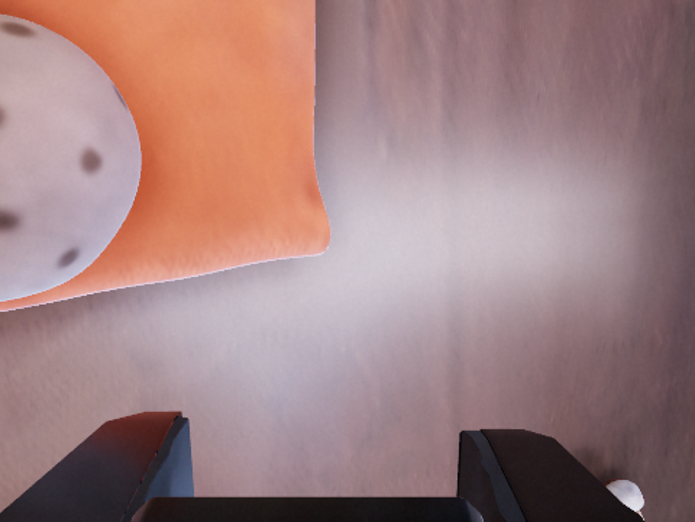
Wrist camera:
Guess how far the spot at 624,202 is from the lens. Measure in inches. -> 9.6
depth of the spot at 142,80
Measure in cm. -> 15.9
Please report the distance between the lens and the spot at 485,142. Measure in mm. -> 214
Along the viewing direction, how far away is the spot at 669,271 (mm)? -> 264
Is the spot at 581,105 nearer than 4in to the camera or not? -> no
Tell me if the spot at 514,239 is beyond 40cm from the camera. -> no
